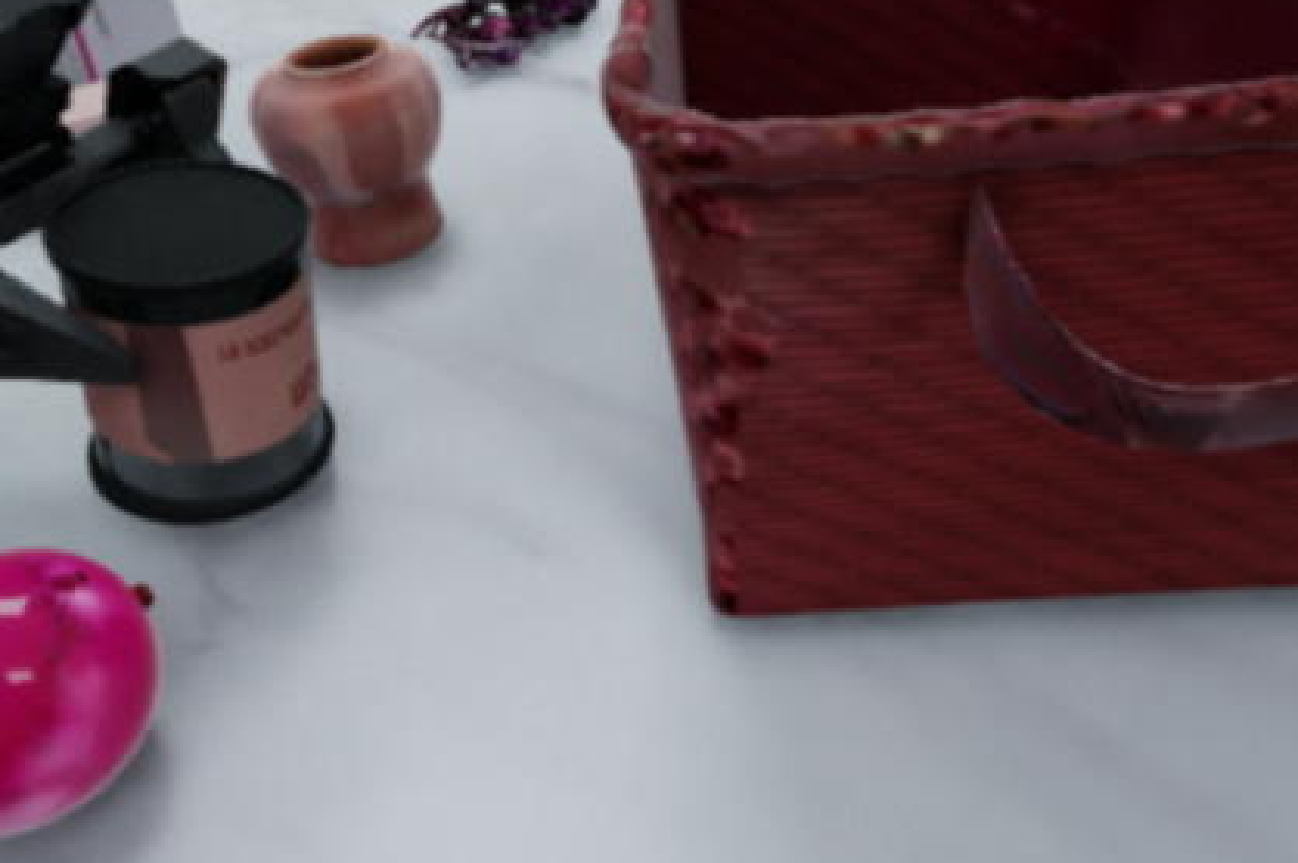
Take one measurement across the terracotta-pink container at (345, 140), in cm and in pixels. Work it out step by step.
Actual span: about 11.9 cm
Edge pixels: (343, 37), (348, 269)
Span in pixels = sqrt((348 - 343)^2 + (269 - 37)^2) = 232 px
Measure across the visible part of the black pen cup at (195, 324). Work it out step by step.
Actual span: about 13.4 cm
Edge pixels: (163, 161), (235, 521)
Span in pixels = sqrt((235 - 163)^2 + (521 - 161)^2) = 367 px
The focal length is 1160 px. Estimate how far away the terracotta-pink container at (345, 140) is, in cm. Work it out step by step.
Distance from the camera = focal length * actual span / span in pixels = 1160 * 11.9 / 232 = 59.5 cm
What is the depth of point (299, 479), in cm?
42.8
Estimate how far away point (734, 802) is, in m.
0.319
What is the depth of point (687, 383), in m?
0.321
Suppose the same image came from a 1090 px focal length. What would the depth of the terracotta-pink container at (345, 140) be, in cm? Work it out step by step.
Distance from the camera = focal length * actual span / span in pixels = 1090 * 11.9 / 232 = 55.9 cm
